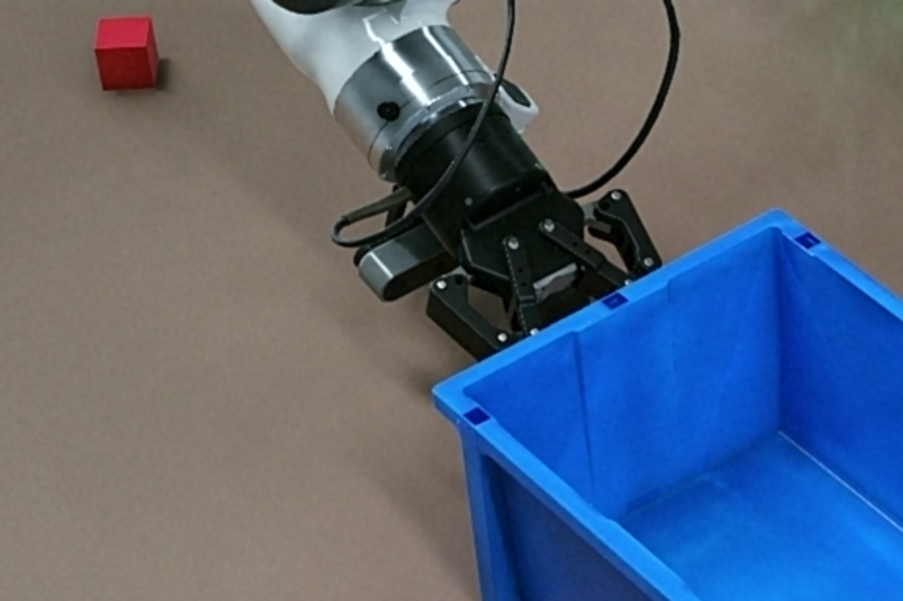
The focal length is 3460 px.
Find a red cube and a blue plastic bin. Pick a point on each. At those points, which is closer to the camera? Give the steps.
Red cube: at (132, 63), depth ≈ 234.6 cm
Blue plastic bin: at (841, 567), depth ≈ 199.4 cm
Comparison: 199.4 < 234.6
Closer: blue plastic bin
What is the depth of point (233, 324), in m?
2.179
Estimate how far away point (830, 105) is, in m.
2.321
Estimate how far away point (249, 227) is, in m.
2.249
